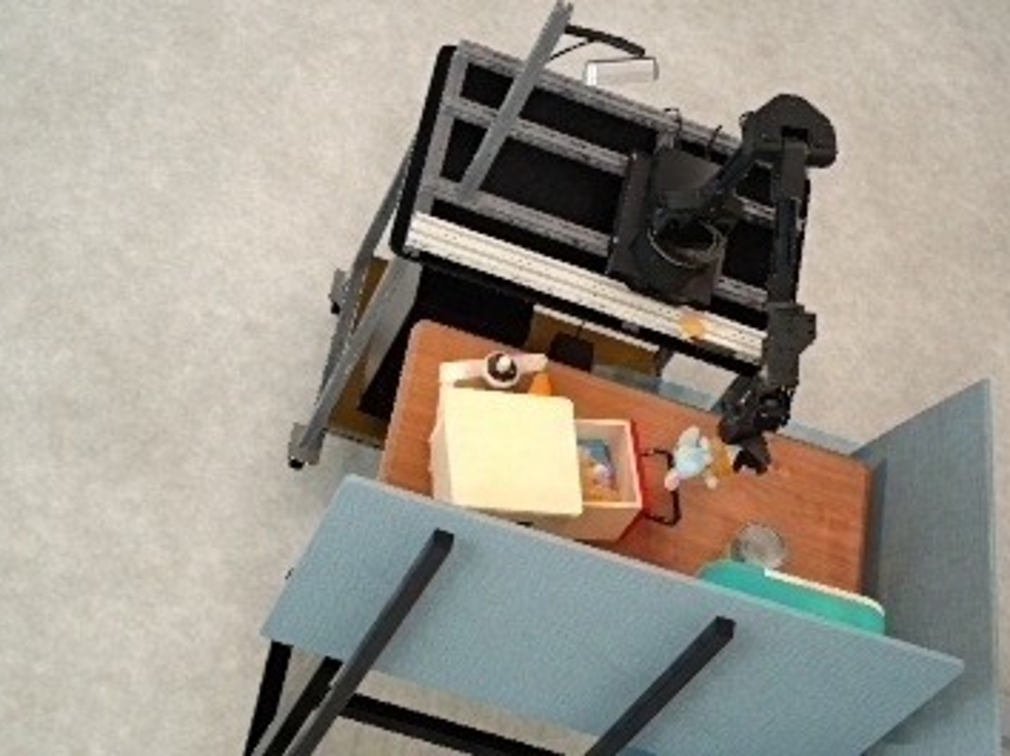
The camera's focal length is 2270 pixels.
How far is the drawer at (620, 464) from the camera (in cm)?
263.2
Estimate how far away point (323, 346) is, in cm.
344.4
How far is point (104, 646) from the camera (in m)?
3.090
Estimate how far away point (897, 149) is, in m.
4.025
